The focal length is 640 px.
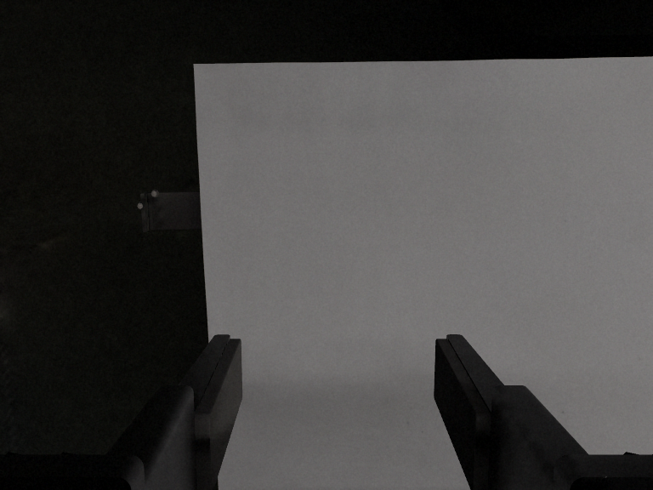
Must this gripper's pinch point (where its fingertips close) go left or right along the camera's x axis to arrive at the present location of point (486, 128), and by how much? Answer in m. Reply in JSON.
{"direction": "right", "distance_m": 0.080}

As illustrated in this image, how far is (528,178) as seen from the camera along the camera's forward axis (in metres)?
0.336

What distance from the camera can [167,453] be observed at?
10.5 cm

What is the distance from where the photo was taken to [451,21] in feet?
3.204

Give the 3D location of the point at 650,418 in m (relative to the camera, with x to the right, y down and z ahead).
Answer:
(0.183, 0.098, 0.361)

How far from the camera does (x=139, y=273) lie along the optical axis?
101.2 centimetres

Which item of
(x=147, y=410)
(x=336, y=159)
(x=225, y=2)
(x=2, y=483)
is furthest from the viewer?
(x=225, y=2)

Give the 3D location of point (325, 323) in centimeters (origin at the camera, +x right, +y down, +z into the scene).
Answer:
(-0.1, 4.2, 34.3)

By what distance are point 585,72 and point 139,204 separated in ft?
0.822

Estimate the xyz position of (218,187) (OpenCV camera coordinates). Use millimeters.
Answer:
(-55, -29, 328)

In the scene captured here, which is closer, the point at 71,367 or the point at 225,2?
the point at 225,2

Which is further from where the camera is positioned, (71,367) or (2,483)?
(71,367)

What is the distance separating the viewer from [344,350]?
0.345 m

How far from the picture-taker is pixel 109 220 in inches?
39.25

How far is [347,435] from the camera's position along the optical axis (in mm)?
353

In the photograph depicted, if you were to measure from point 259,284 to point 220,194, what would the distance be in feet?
0.169

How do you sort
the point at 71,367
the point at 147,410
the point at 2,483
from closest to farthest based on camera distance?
the point at 2,483 < the point at 147,410 < the point at 71,367

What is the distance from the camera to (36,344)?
3.352 feet

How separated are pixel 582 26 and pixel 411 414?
63.6 cm

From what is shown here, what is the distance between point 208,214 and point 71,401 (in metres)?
0.837

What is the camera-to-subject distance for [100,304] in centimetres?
101.7

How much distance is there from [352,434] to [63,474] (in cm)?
28.1

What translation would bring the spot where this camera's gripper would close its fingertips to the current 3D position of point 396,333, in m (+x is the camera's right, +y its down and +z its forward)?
(0.035, 0.014, 0.169)

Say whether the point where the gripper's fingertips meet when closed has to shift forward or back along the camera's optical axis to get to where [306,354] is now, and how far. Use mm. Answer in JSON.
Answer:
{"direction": "forward", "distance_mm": 169}

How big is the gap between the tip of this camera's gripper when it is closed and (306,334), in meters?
0.168

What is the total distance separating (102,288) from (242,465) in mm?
731

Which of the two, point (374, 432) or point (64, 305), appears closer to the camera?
point (374, 432)
